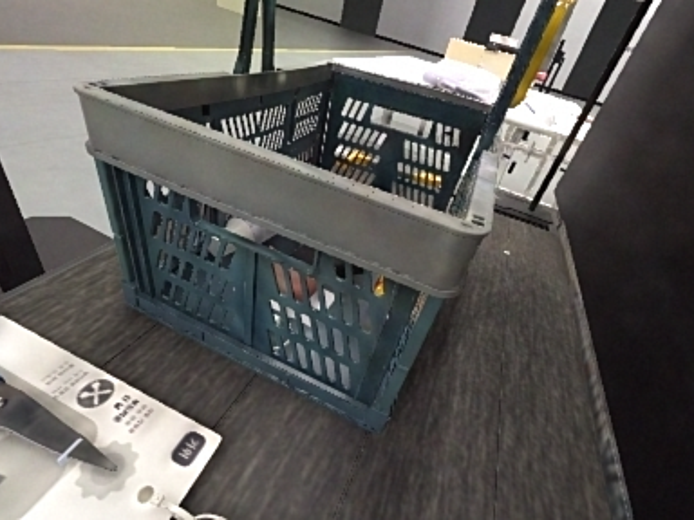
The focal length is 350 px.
how far apart the teal basket at (241, 183) and the surface at (615, 55)
(in centimeters)
49.5 centimetres.
If you measured from the camera, would the teal basket at (241, 183) or the surface at (591, 201) be closer?
The teal basket at (241, 183).
Work out how far the surface at (615, 55) is from the camera's viewpoint. (in centimeters)
40.9 centimetres.
Taking depth into account, what's the distance between the surface at (326, 71) and the surface at (591, 201)? (in centimeters)
36.7 centimetres.
What's the z-distance of the surface at (326, 71) from the camera? (in centimeters)
38.0 centimetres.
Work out how far the surface at (17, 457) is from the camera's viewpoint. (in centimeters)
16.3 centimetres.
For this image, determine the depth of the surface at (331, 147). (in centimeters)
43.8 centimetres.
At what distance from the camera does the surface at (129, 519) appear? (in centimeters)
15.3 centimetres.
